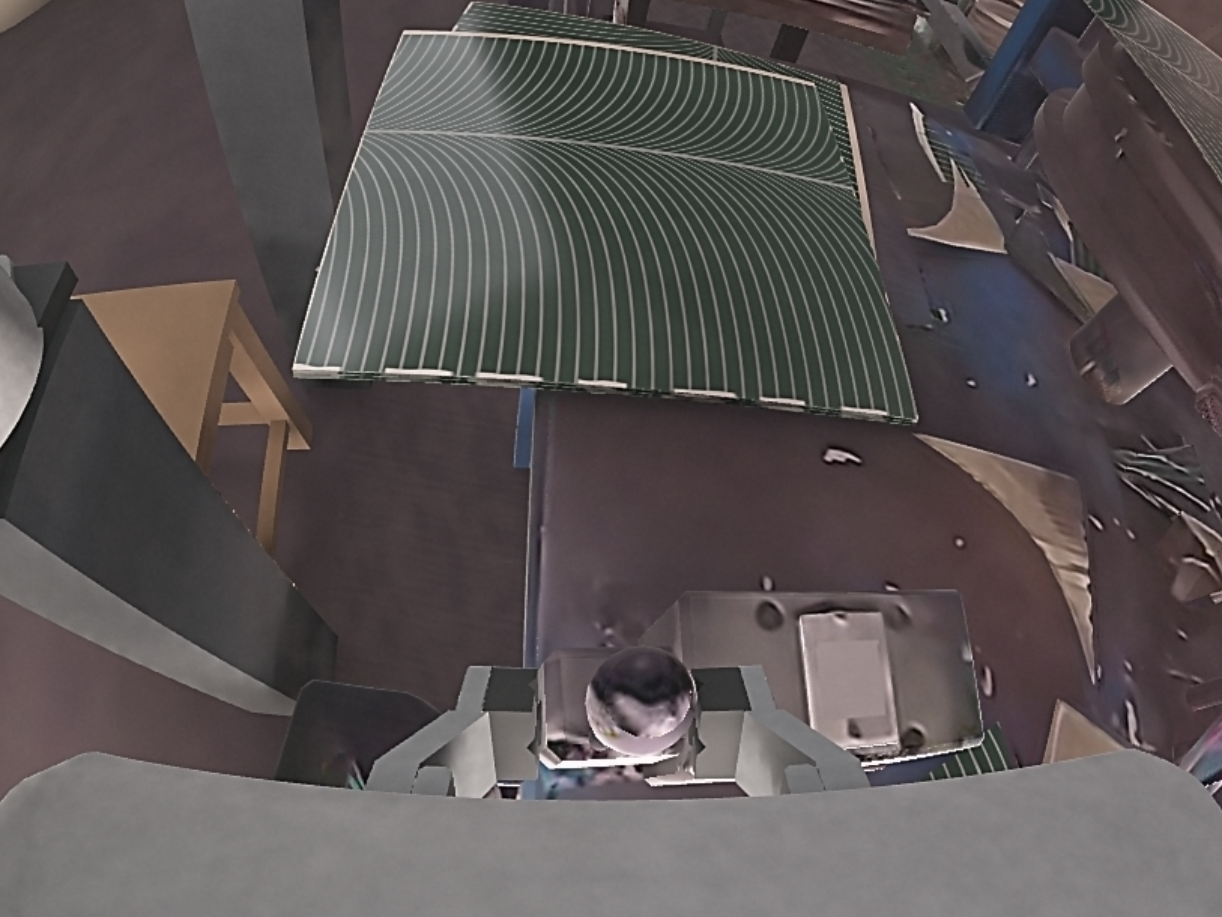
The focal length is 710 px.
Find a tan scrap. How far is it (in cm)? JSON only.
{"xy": [1057, 510], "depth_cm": 40.6}
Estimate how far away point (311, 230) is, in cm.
89.9
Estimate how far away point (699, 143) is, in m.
0.471
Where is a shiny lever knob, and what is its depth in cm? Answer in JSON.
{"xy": [645, 720], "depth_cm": 12.1}
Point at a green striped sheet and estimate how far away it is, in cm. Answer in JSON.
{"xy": [621, 226], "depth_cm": 42.3}
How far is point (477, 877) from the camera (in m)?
0.080
